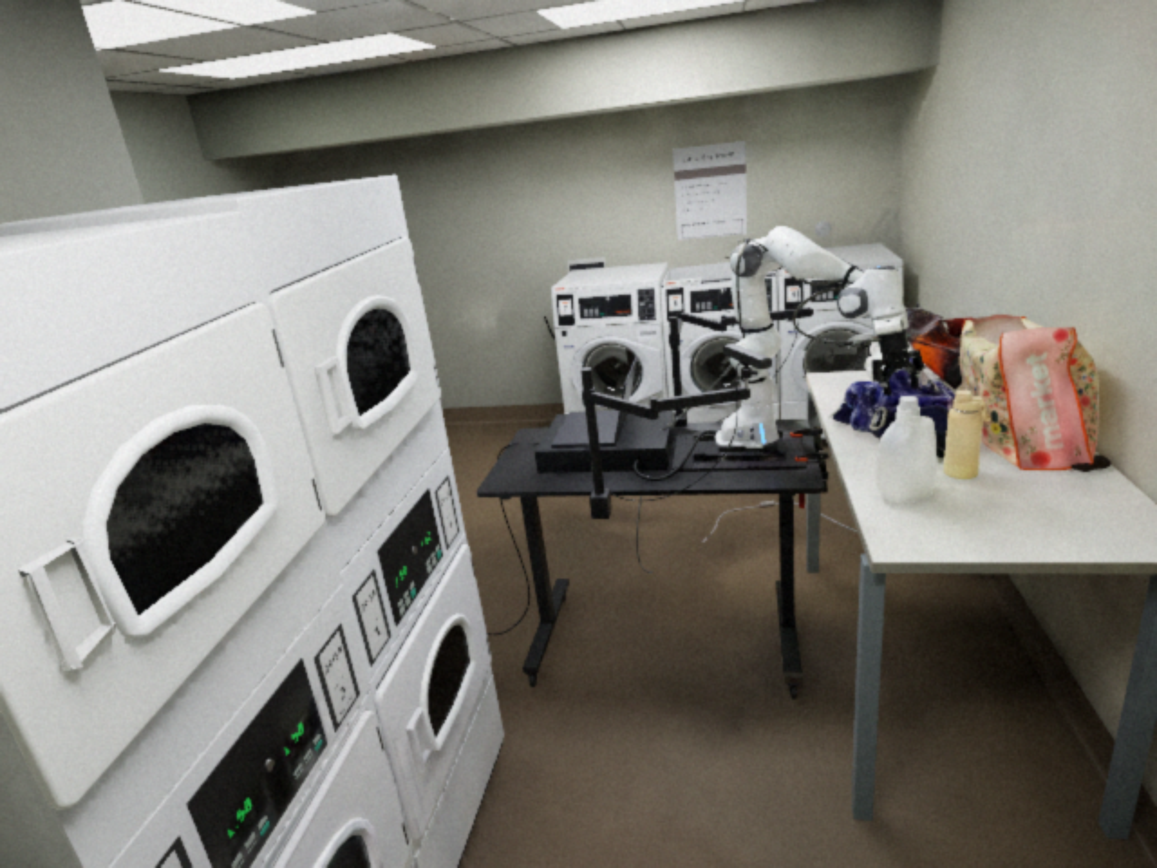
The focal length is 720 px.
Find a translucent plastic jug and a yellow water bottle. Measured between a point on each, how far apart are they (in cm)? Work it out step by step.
Translucent plastic jug: pixel (906, 481), depth ≈ 200.1 cm
Yellow water bottle: pixel (968, 442), depth ≈ 208.5 cm
Offset in the image plane ≈ 24.1 cm
Depth offset = 208.5 − 200.1 = 8.4 cm
Distance = √(offset in the image plane² + depth offset²) = √(24.1² + 8.4²) = 25.5 cm
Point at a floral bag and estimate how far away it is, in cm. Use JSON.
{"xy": [1034, 433], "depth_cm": 212.0}
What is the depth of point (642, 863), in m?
2.123
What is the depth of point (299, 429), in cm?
136.1
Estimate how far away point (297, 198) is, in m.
1.435
